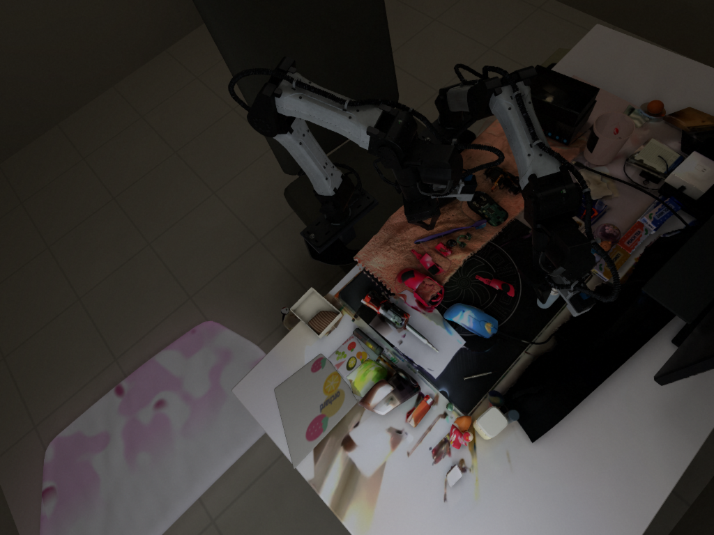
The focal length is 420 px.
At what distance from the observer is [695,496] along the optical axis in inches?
51.46

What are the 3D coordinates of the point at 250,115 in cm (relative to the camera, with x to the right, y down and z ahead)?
(-19.6, -28.2, 77.5)

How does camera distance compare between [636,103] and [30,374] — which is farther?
[30,374]

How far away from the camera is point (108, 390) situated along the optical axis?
175.6 cm

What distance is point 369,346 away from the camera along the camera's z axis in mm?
935

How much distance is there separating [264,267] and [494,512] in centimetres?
137.4

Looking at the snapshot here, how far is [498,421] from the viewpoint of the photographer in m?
0.772

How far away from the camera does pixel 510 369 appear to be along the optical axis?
2.906 feet

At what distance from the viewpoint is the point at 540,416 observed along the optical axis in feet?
2.623

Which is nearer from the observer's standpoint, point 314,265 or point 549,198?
point 549,198

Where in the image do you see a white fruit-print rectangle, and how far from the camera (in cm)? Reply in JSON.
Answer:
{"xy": [305, 393], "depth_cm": 92.9}

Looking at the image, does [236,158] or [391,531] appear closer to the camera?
[391,531]

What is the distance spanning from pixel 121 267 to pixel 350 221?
1447mm

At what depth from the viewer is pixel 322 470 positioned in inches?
33.82

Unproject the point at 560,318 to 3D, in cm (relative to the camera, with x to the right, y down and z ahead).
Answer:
(44.5, 11.2, 91.4)

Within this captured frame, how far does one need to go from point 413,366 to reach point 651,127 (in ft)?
2.871

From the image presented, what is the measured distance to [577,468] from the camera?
79.3 cm

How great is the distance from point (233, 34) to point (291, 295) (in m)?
1.035

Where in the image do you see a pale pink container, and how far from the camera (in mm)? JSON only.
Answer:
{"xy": [606, 143], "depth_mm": 978}
